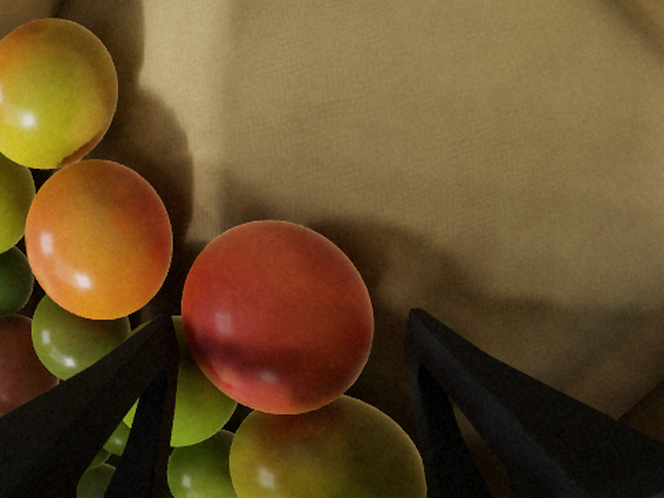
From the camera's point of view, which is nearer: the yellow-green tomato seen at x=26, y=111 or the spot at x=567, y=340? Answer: the yellow-green tomato seen at x=26, y=111
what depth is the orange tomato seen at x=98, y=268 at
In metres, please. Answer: about 0.106 metres
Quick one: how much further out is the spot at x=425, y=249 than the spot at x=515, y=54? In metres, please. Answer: about 0.021 metres
